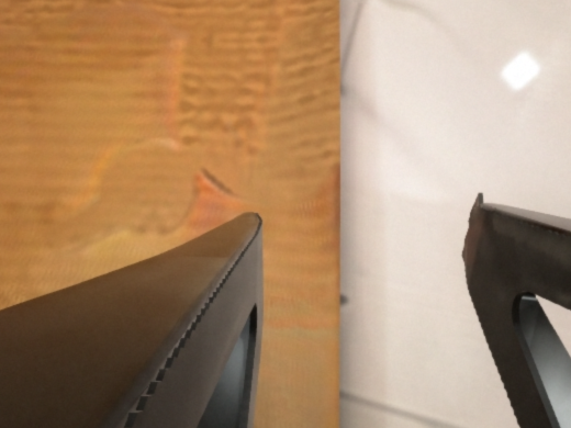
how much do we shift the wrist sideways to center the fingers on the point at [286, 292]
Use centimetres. left by 1.6
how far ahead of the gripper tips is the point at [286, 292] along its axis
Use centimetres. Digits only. 4.7
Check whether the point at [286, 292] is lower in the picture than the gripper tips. yes
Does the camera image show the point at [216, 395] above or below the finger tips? below
